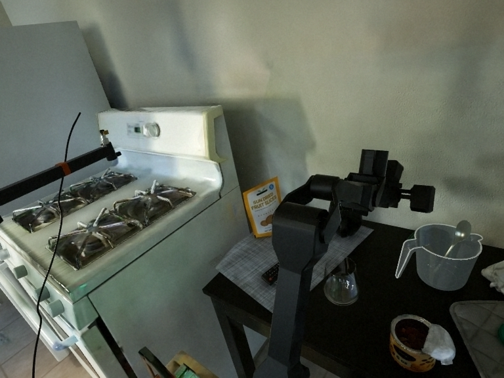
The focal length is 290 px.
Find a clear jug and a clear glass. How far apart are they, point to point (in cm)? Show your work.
Clear jug: pixel (455, 270), depth ≈ 65.9 cm
Clear glass: pixel (340, 293), depth ≈ 68.5 cm
Offset across the image ≈ 25.6 cm
Depth offset = 68.5 - 65.9 = 2.6 cm
Total distance = √(offset across the image² + depth offset²) = √(25.6² + 2.6²) = 25.7 cm
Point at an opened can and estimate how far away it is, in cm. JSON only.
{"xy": [396, 349], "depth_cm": 57.3}
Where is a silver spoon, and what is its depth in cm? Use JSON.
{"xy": [463, 226], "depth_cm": 70.8}
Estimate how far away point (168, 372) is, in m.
0.606
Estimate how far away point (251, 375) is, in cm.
104.4
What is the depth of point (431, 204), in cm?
65.5
